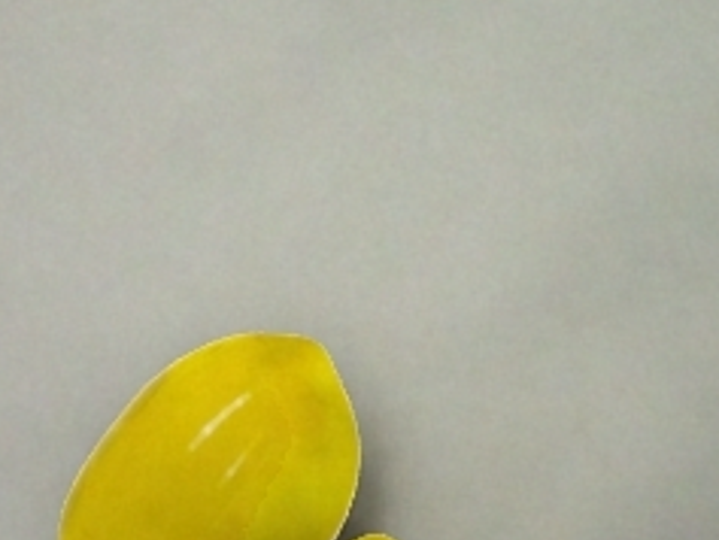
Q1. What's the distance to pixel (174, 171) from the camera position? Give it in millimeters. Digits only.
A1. 217

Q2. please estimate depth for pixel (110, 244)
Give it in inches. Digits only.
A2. 8.3

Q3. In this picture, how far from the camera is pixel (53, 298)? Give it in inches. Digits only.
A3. 8.1

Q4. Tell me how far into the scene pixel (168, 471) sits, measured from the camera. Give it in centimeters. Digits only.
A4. 11.6

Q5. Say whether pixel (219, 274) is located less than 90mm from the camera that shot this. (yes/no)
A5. no

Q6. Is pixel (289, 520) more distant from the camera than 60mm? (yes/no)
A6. yes

